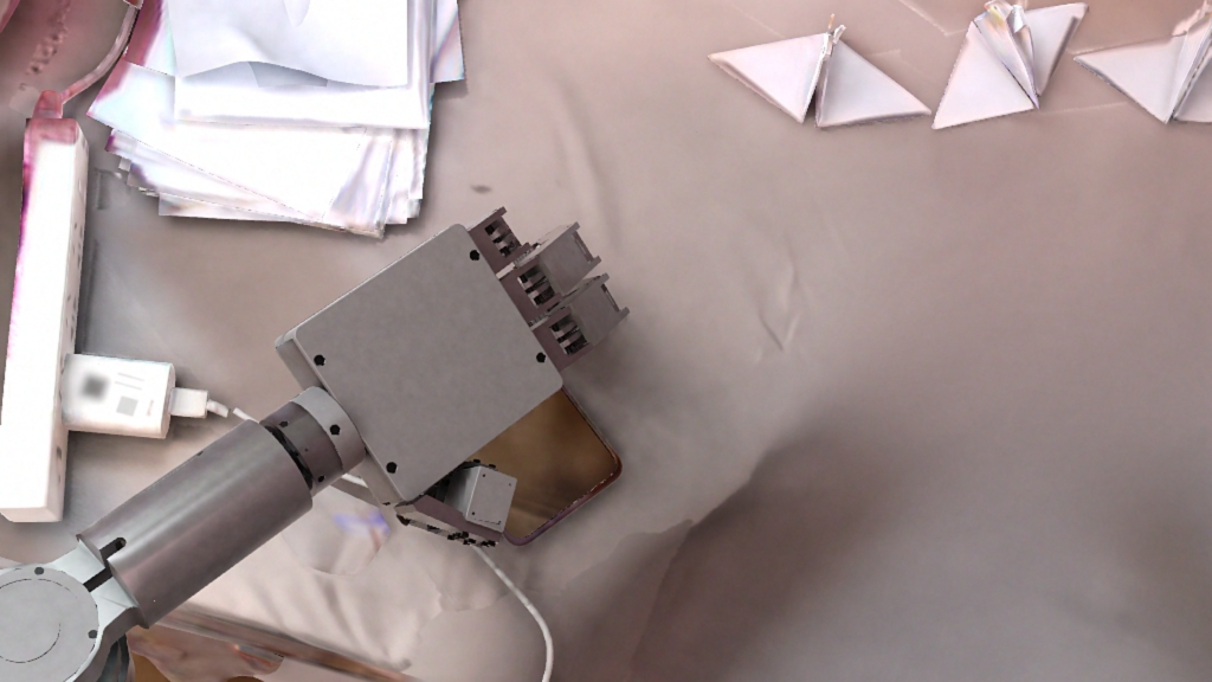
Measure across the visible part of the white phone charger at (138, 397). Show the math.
True size ~ 8.8 cm
Endpoints: (62, 391), (227, 406)
Size in pixels = sqrt((227 - 62)**2 + (406 - 391)**2) = 166 px
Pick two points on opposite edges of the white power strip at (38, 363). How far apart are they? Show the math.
True size ~ 24.8 cm
Endpoints: (27, 522), (59, 94)
Size in pixels = sqrt((59 - 27)**2 + (522 - 94)**2) = 429 px
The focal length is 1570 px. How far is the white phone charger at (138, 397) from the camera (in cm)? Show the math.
Distance = focal length * true size / size in pixels = 1570 * 8.8 / 166 = 83.2 cm
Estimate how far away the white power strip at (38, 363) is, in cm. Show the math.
Distance = focal length * true size / size in pixels = 1570 * 24.8 / 429 = 90.8 cm
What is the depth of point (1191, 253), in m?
0.973
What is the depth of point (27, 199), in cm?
86.8
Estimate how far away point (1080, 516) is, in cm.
91.4
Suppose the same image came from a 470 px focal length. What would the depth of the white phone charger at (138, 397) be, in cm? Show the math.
Distance = focal length * true size / size in pixels = 470 * 8.8 / 166 = 24.9 cm
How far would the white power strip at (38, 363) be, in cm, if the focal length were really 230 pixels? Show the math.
Distance = focal length * true size / size in pixels = 230 * 24.8 / 429 = 13.3 cm
